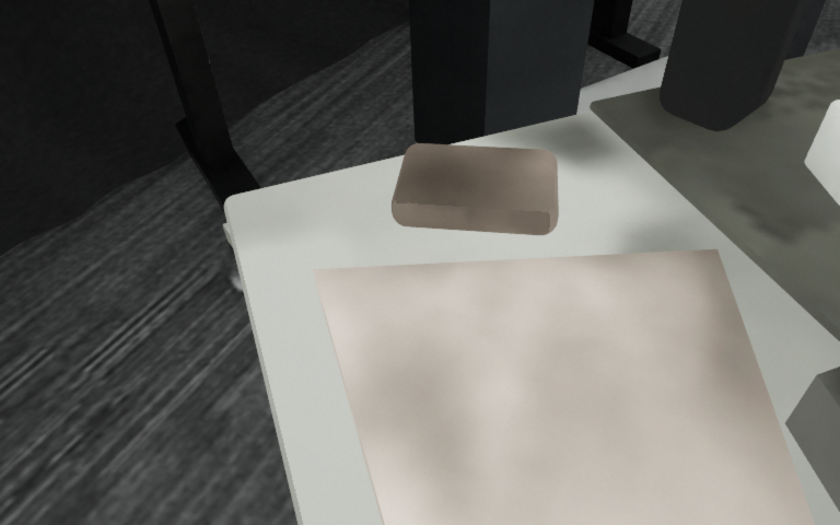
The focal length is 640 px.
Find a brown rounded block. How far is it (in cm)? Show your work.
Pixel: (455, 196)
Edge pixels: (396, 185), (557, 193)
Apparent size = sqrt((557 - 396)**2 + (193 - 185)**2) = 161 px
Actual size ~ 4.8 cm
Depth = focal length * actual size / apparent size = 640 * 4.8 / 161 = 19.1 cm
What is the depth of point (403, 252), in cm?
18.8
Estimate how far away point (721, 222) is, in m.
0.188
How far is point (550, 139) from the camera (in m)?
0.229
